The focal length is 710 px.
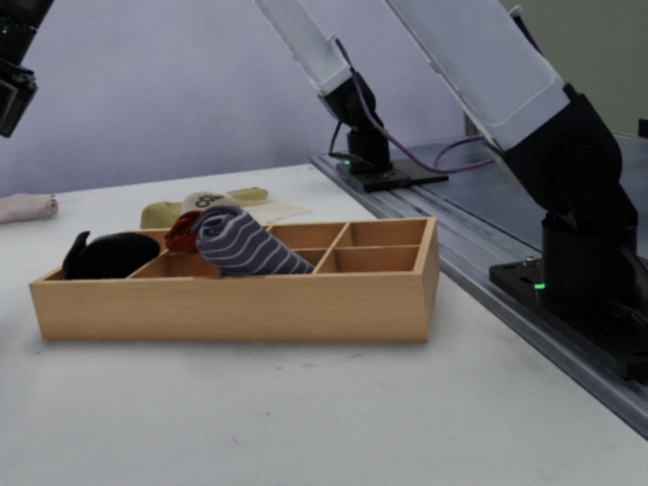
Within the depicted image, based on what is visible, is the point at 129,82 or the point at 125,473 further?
the point at 129,82

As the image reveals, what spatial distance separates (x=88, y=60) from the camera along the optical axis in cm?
123.7

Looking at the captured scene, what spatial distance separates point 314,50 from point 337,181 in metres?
0.215

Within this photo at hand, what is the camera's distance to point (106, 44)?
1.238m

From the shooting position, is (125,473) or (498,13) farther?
(498,13)

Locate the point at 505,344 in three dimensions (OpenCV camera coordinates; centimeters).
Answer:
(12.6, 7.1, 49.1)

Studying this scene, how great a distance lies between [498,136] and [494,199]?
17.41 inches

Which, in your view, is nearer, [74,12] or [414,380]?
[414,380]

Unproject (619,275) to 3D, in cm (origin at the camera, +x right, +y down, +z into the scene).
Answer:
(19.7, 2.2, 47.1)

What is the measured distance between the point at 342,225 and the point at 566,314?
0.230 m

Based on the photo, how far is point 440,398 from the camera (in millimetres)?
426

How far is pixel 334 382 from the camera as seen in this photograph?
1.503 feet

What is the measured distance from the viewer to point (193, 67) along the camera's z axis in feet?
4.194

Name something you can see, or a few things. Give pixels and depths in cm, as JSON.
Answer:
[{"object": "pale rolled cloth", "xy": [23, 204], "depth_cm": 100.6}, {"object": "striped rolled cloth", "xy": [224, 248], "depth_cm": 50.8}, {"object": "light wooden box", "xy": [372, 266], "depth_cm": 57.4}]

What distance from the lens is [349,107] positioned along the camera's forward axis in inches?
39.54

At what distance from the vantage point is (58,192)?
1.264 m

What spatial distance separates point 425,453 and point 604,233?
0.647ft

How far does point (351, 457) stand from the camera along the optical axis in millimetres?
374
